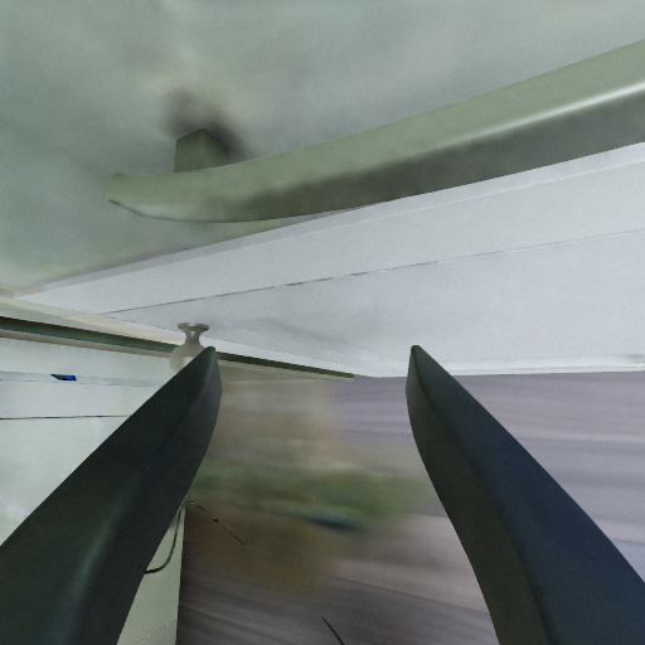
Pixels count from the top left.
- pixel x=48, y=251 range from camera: 6.2 inches
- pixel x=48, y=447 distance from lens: 29.5 inches
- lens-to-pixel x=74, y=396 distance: 31.5 inches
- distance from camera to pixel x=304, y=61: 2.7 inches
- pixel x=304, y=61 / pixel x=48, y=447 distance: 35.2 inches
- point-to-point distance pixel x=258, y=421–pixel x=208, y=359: 37.0 inches
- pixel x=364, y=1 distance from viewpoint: 2.3 inches
